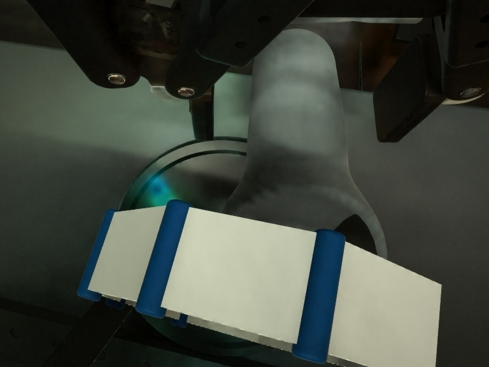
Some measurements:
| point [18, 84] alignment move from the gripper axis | 13.0 centimetres left, 4.3 centimetres up. |
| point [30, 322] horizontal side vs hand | Left. |
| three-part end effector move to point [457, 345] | 9.0 centimetres right, 8.6 centimetres down, 7.5 centimetres forward. |
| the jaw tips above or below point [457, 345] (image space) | Above. |
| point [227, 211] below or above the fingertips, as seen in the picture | Below. |
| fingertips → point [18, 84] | 14.2 centimetres. |
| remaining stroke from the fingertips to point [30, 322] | 9.1 centimetres. |
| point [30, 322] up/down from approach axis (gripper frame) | 7.5 centimetres down. |
